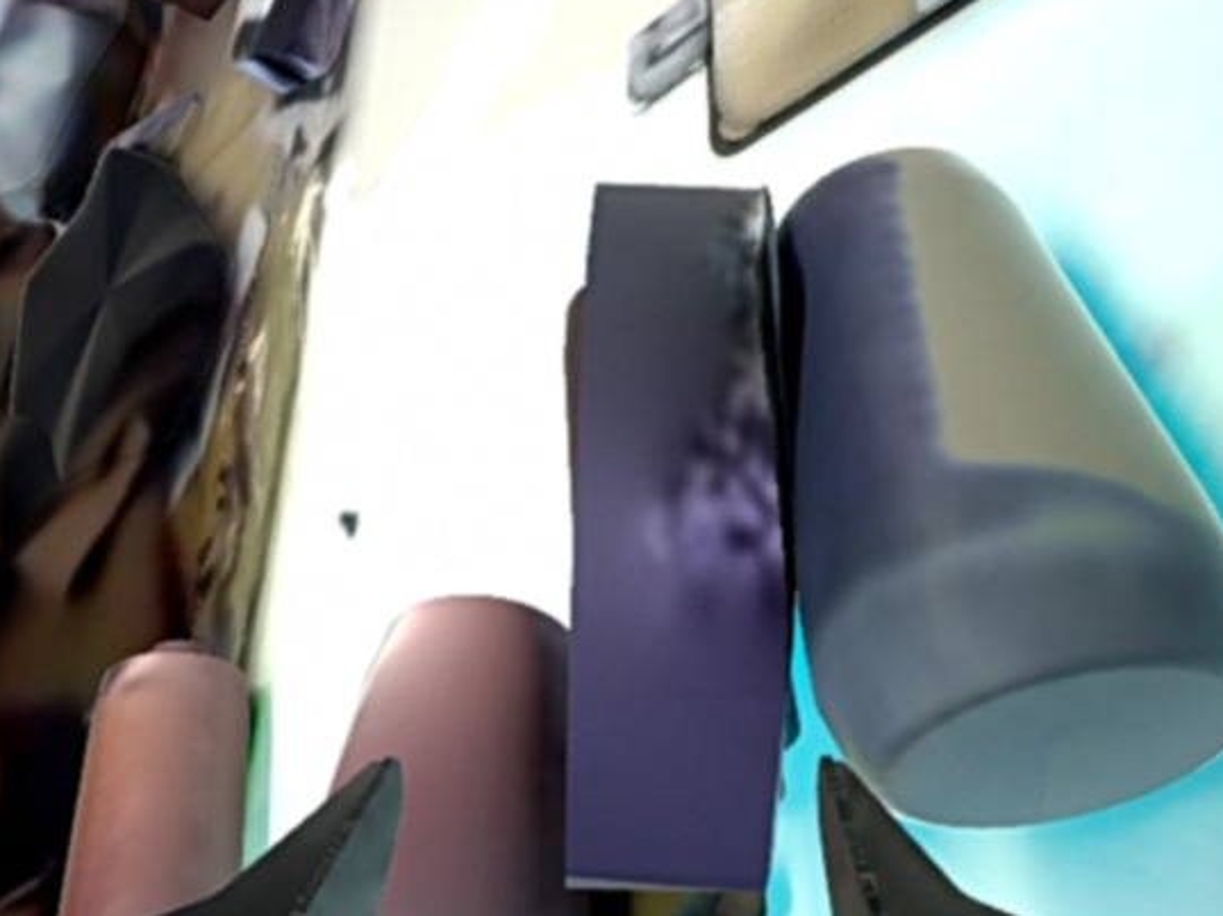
- more distant of the tapered cylinder @ [992, 585] / the dark purple block @ [635, 773]: the dark purple block
- breadth of the dark purple block @ [635, 773]: 32 millimeters
- length (the dark purple block @ [635, 773]): 113 millimeters
